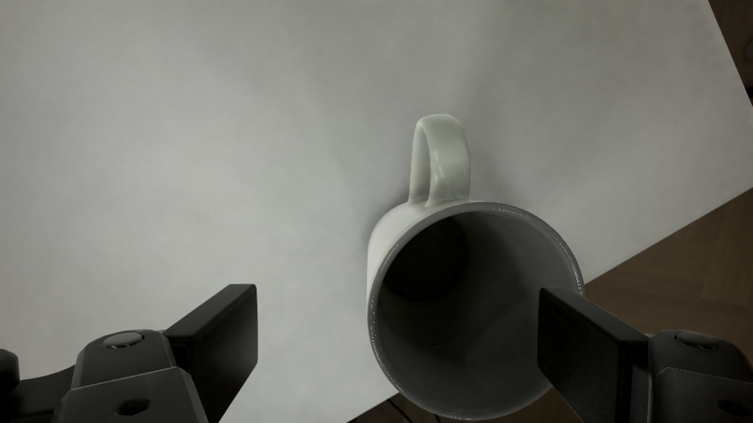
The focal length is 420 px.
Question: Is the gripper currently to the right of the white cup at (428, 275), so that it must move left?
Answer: no

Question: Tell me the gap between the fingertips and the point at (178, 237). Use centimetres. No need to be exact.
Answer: About 20 centimetres.

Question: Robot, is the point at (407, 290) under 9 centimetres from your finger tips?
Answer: no

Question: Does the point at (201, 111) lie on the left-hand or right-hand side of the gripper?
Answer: Left, I think.

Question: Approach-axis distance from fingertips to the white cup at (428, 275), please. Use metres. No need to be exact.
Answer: 0.16 metres ahead.

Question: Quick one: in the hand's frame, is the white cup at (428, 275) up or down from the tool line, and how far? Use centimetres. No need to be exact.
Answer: It's 3 centimetres down.

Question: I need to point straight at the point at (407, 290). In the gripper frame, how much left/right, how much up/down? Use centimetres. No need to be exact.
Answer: You'd move 2 centimetres right and 4 centimetres down.

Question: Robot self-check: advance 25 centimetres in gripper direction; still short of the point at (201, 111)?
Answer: no

